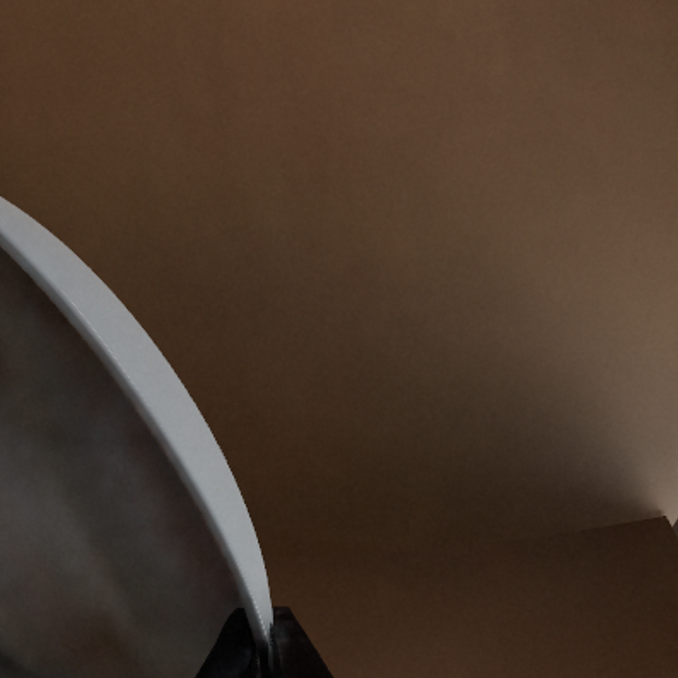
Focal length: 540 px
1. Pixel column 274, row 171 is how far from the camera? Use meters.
0.360
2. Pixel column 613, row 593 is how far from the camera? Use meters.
0.530
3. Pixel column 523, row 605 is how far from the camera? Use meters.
0.519
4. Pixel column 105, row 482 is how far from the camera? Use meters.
0.094
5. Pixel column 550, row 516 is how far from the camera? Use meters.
0.581
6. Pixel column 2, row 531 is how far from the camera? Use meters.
0.111
